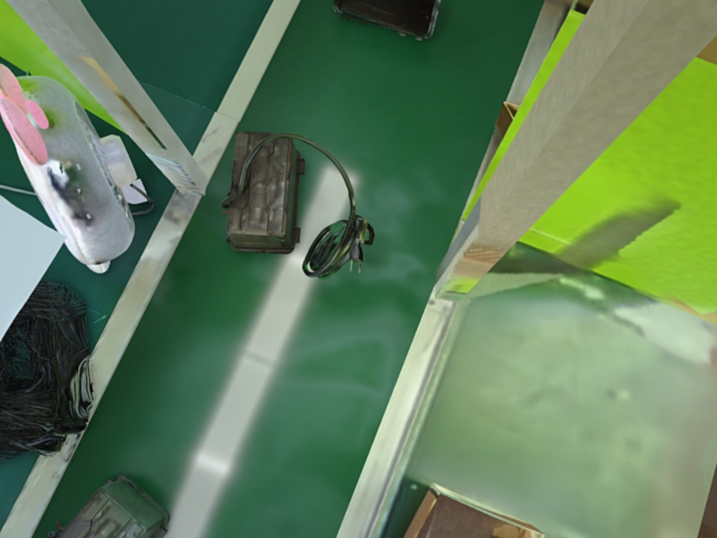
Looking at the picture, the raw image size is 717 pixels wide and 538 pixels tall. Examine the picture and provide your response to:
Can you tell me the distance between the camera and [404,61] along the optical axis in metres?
1.01

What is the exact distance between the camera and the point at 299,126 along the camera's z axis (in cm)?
98.2

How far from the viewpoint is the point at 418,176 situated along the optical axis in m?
0.96

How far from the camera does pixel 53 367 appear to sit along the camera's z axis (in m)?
0.84

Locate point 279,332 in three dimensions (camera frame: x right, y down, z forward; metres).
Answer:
(-0.121, 0.098, 0.905)

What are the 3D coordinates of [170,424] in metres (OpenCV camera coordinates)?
(-0.279, 0.231, 0.873)

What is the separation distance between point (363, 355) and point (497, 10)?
2.134 ft

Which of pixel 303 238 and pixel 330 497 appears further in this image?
pixel 303 238

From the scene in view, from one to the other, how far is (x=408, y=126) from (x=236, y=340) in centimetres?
44.9

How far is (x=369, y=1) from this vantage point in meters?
1.02

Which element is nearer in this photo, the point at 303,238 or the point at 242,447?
the point at 242,447

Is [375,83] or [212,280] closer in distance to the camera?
[212,280]

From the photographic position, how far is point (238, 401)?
0.88 metres

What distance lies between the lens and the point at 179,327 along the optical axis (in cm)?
90.5

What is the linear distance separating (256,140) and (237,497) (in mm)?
526

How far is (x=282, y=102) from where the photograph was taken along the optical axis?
3.251 feet

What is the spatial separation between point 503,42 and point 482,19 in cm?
5.8
